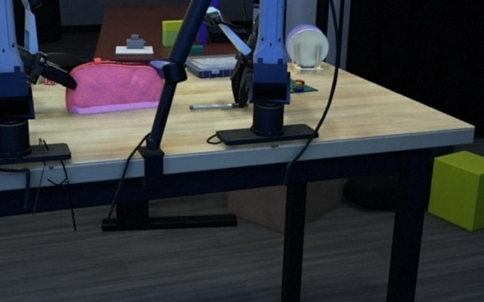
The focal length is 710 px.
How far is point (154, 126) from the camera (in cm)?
131.8
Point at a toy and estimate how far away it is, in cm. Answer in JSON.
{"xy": [298, 87], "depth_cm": 184.9}
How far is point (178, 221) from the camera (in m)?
3.14
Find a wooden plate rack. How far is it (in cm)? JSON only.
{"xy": [316, 69], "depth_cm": 206.1}
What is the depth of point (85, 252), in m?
2.91
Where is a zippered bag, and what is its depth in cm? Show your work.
Position in the image: (112, 90)
Edge pixels: (111, 61), (116, 111)
Apparent size = sqrt((116 - 111)^2 + (111 - 61)^2) = 50 px
Real size ≈ 11.6 cm
Distance = focal length * real size / apparent size = 710 * 11.6 / 50 = 164.7 cm
